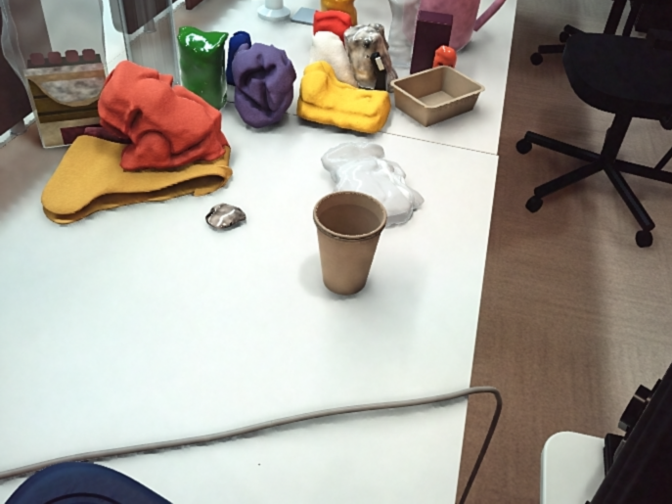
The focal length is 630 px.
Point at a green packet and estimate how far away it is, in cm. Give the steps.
Position in the image: (203, 59)
Endpoints: (180, 67), (224, 69)
Span in pixels = √((224 − 180)² + (69 − 67)²) = 44 px
Physical span ≈ 6.8 cm
Depth = focal length × physical span / span in pixels = 630 × 6.8 / 44 = 97.4 cm
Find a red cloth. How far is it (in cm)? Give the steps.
Position in the image: (128, 93)
Endpoints: (99, 121), (209, 103)
Span in pixels = √((209 − 99)² + (121 − 103)²) = 111 px
Physical span ≈ 14.8 cm
Depth = focal length × physical span / span in pixels = 630 × 14.8 / 111 = 84.0 cm
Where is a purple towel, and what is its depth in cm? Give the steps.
Position in the image: (266, 94)
Endpoints: (262, 44), (267, 126)
Span in pixels = √((267 − 262)² + (126 − 44)²) = 82 px
Physical span ≈ 12.7 cm
Depth = focal length × physical span / span in pixels = 630 × 12.7 / 82 = 97.6 cm
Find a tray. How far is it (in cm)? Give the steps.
Position in the image: (433, 104)
Endpoints: (397, 107), (478, 82)
Span in pixels = √((478 − 397)² + (107 − 82)²) = 85 px
Physical span ≈ 14.9 cm
Depth = focal length × physical span / span in pixels = 630 × 14.9 / 85 = 110.4 cm
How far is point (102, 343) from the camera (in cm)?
65.5
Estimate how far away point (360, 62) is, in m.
1.094
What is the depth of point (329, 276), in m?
0.725
